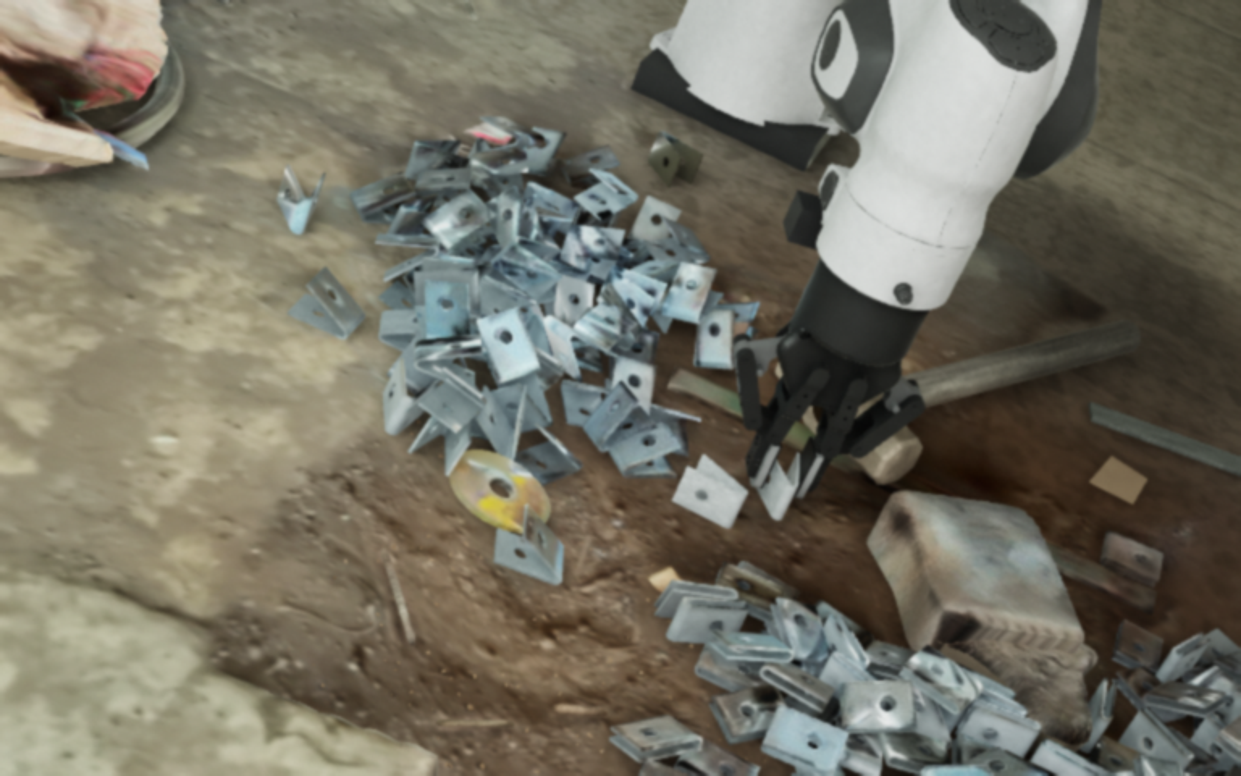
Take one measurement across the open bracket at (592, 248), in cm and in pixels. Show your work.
Real size: about 4.3 cm
Endpoints: (564, 240), (618, 256)
Size in pixels = sqrt((618 - 564)^2 + (256 - 240)^2) = 56 px
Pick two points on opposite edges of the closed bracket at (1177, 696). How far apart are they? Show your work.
Real size: about 4.4 cm
Endpoints: (1150, 691), (1221, 706)
Size in pixels = sqrt((1221 - 1150)^2 + (706 - 691)^2) = 73 px
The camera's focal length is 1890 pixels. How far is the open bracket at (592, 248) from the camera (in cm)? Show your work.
Distance from the camera = focal length * real size / size in pixels = 1890 * 4.3 / 56 = 145.1 cm
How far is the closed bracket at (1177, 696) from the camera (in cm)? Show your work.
Distance from the camera = focal length * real size / size in pixels = 1890 * 4.4 / 73 = 113.9 cm
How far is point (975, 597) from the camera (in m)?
1.175
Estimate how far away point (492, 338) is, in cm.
118.4
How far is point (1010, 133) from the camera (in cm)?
107.3
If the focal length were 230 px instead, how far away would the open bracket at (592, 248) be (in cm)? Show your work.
Distance from the camera = focal length * real size / size in pixels = 230 * 4.3 / 56 = 17.7 cm
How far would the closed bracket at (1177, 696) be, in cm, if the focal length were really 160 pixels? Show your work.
Distance from the camera = focal length * real size / size in pixels = 160 * 4.4 / 73 = 9.6 cm
